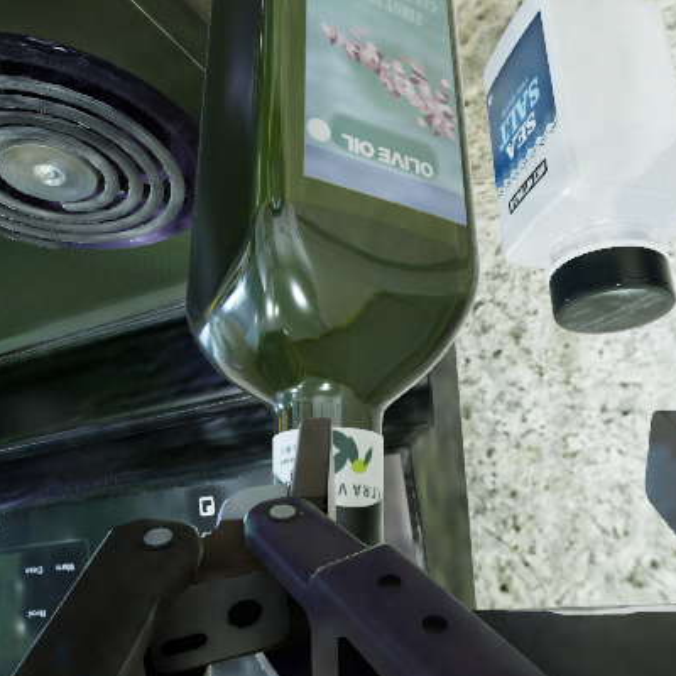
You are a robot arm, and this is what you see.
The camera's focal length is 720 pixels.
Looking at this photo, is the point at (54,414) or the dark green oil bottle at (337,201) farther from where the picture was taken? Return JSON. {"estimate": "point at (54,414)"}
In terms of depth, which comes first from the camera: the point at (566,460) or the small white container at (560,176)? Return JSON. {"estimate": "small white container at (560,176)"}
So how far is the small white container at (560,176) from the point at (401,577), in cm? Return JSON. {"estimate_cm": 26.2}
